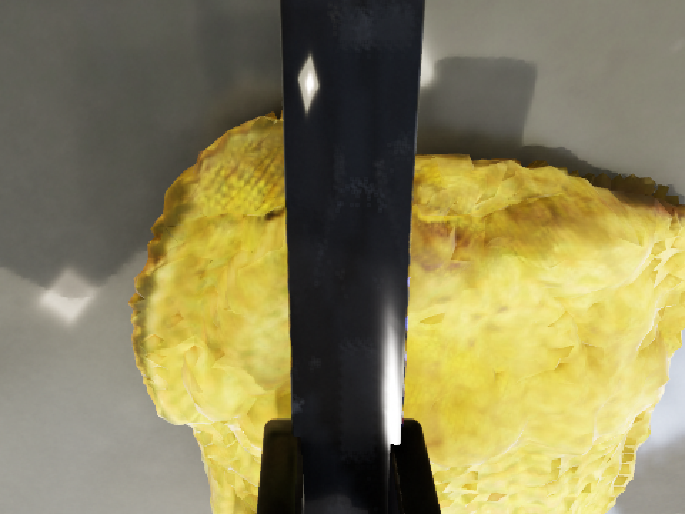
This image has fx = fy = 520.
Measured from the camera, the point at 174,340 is 4.8 in away.
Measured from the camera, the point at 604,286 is 5.3 in away.
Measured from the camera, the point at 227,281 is 4.5 in away.
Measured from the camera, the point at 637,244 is 5.1 in away.
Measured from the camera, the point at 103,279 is 6.4 in away.
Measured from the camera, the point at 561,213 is 5.2 in away.
